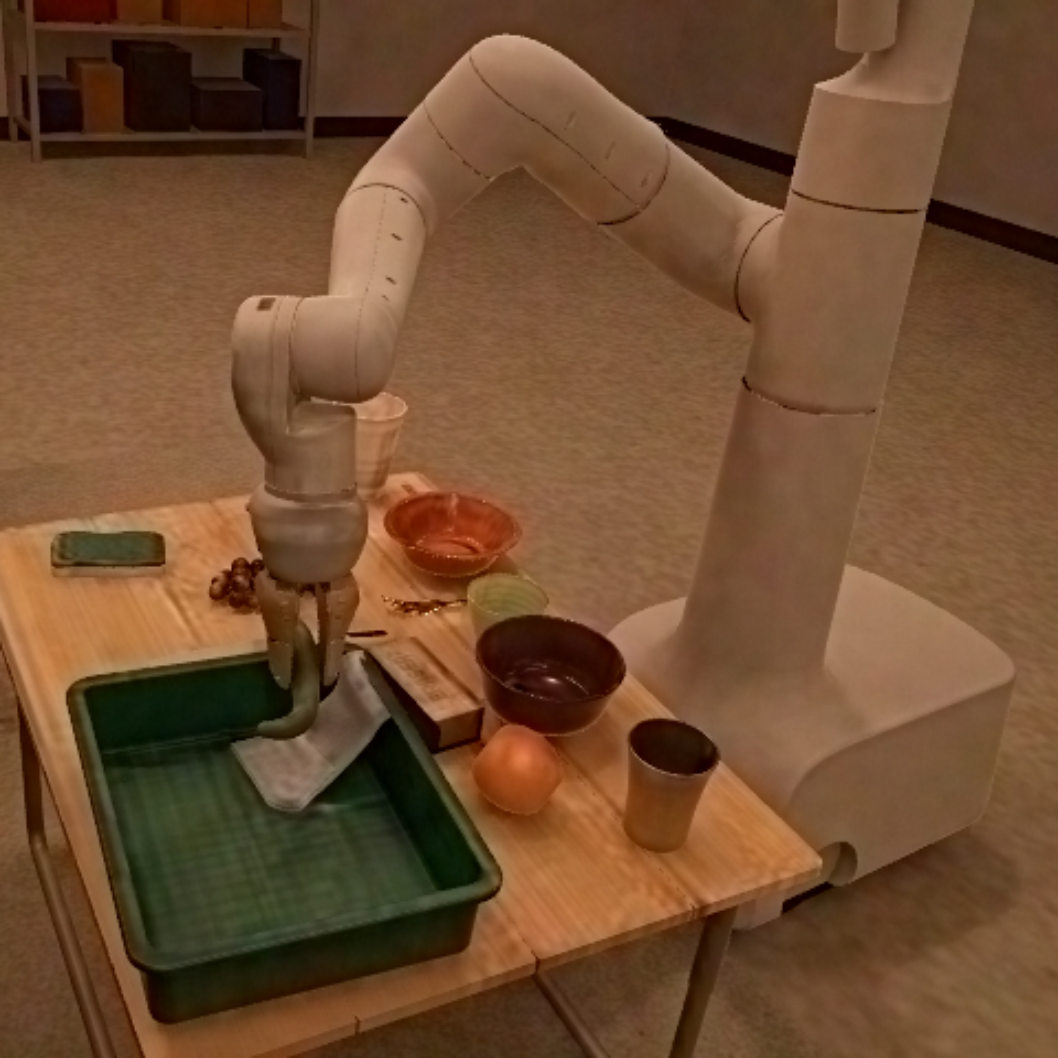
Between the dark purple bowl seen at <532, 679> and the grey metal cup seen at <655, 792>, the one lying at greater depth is the dark purple bowl.
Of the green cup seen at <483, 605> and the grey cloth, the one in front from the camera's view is the grey cloth.
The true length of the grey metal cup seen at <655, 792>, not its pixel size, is 0.113 metres.
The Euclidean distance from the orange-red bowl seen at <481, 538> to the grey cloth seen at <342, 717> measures 0.433 metres.
